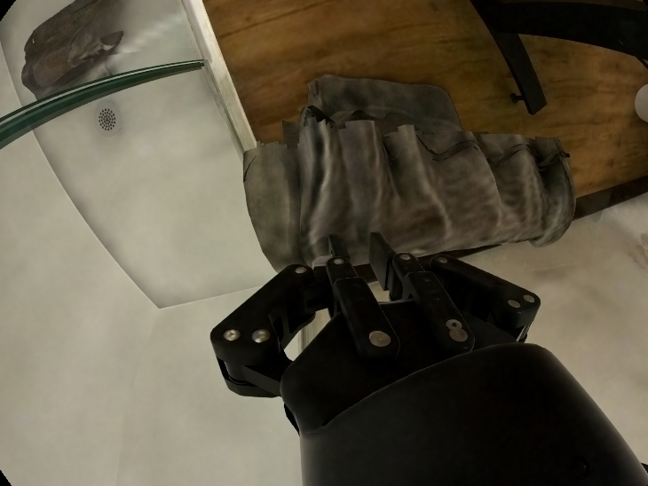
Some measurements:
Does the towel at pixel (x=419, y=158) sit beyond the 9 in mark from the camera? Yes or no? No
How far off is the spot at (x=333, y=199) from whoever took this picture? 6.7 in
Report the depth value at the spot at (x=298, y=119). 25.6 in
